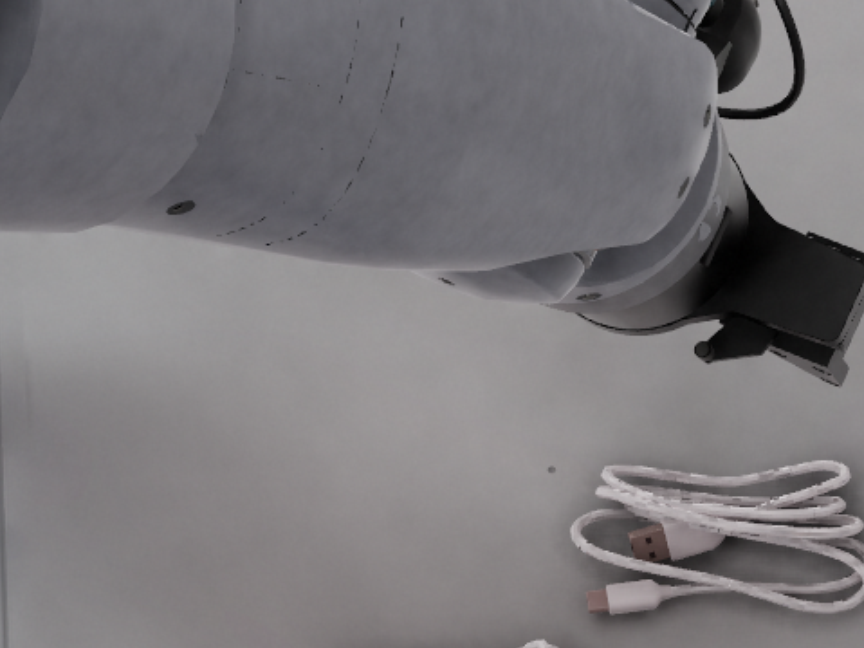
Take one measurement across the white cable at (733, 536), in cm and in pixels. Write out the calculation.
Real span ≈ 9.3 cm
Edges: (571, 536), (844, 536)
Span in the image = 844 - 571 = 273 px
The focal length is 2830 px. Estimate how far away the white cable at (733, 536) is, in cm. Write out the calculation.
Depth = focal length · real span / span in the image = 2830 · 9.3 / 273 = 96.4 cm
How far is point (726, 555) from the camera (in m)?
0.98
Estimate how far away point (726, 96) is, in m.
1.07
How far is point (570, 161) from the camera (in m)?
0.63
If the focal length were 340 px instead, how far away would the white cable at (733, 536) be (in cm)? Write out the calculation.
Depth = focal length · real span / span in the image = 340 · 9.3 / 273 = 11.6 cm
